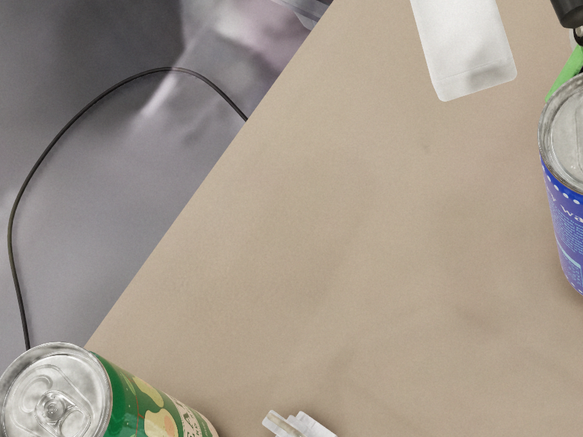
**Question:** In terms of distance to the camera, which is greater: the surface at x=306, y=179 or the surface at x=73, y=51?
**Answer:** The surface at x=73, y=51.

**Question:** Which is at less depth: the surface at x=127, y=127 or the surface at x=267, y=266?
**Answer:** The surface at x=267, y=266.

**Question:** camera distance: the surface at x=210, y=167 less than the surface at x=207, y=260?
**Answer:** Nope.

